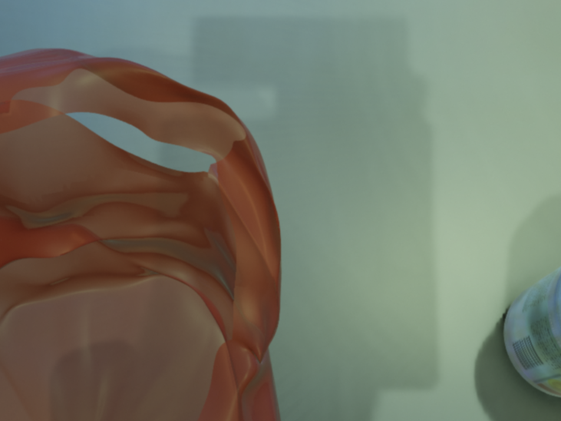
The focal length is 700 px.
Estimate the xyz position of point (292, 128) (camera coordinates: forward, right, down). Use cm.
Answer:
(37.3, 0.7, -4.3)

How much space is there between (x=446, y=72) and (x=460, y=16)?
3.7 centimetres

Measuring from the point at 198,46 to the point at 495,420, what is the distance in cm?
24.5

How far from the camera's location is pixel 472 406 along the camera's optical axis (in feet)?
1.073

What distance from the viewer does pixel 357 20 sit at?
15.53 inches

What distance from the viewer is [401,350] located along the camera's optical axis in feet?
1.100

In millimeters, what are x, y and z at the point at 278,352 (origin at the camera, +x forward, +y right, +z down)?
(335, -1, 67)

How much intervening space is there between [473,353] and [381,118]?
129mm

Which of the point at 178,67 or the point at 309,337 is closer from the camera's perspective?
the point at 309,337

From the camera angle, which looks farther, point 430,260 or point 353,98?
point 353,98

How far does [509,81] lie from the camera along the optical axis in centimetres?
38.2

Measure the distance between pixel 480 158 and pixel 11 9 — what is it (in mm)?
272

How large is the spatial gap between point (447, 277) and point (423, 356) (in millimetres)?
41

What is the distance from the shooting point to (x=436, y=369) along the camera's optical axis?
0.332 meters

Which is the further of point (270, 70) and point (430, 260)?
point (270, 70)

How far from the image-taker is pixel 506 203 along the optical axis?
14.14 inches

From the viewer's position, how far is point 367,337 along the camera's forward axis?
1.106 ft

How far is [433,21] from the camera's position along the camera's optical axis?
394 mm

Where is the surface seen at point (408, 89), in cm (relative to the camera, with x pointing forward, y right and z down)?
(38.0, 6.9, -6.5)

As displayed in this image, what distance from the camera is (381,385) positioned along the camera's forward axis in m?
0.330
